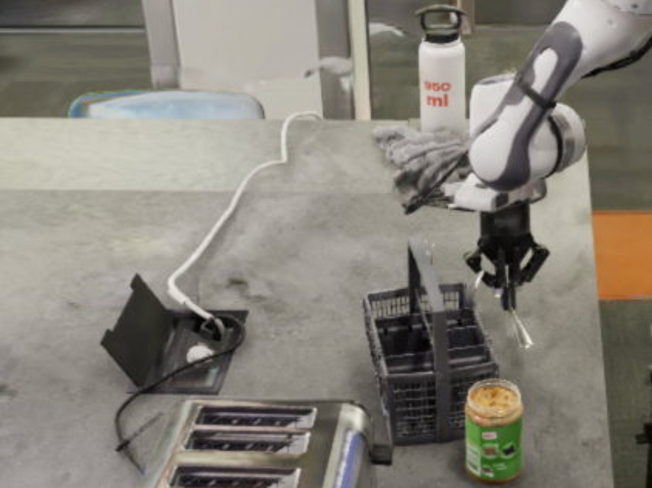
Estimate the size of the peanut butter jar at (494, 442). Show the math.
Actual size ≈ 13.5 cm
Opposite edges: (494, 380), (494, 486)
Size in pixels = 486 − 380 = 106 px
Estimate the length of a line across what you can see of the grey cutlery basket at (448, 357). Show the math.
Actual size ≈ 27.6 cm
Opposite edges: (407, 255), (454, 440)
Size in pixels = √((454 − 407)² + (440 − 255)²) = 191 px
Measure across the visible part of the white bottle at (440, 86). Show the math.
Actual size ≈ 8.9 cm
Opposite edges: (420, 86), (465, 86)
Size in pixels = 465 − 420 = 45 px
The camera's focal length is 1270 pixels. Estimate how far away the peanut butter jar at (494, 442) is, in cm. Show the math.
Distance from the camera = focal length × actual size ÷ size in pixels = 1270 × 13.5 ÷ 106 = 161.7 cm
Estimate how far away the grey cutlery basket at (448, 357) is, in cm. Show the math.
Distance from the camera = focal length × actual size ÷ size in pixels = 1270 × 27.6 ÷ 191 = 183.5 cm
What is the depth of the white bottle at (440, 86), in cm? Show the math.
Distance from the camera = focal length × actual size ÷ size in pixels = 1270 × 8.9 ÷ 45 = 251.2 cm
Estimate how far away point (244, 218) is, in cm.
230.6
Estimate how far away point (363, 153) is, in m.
2.561
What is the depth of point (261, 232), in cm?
225.8
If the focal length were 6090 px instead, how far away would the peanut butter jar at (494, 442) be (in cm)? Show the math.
Distance from the camera = focal length × actual size ÷ size in pixels = 6090 × 13.5 ÷ 106 = 775.6 cm
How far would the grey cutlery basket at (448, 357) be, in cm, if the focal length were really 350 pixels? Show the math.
Distance from the camera = focal length × actual size ÷ size in pixels = 350 × 27.6 ÷ 191 = 50.6 cm
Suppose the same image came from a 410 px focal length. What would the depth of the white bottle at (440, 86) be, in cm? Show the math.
Distance from the camera = focal length × actual size ÷ size in pixels = 410 × 8.9 ÷ 45 = 81.1 cm
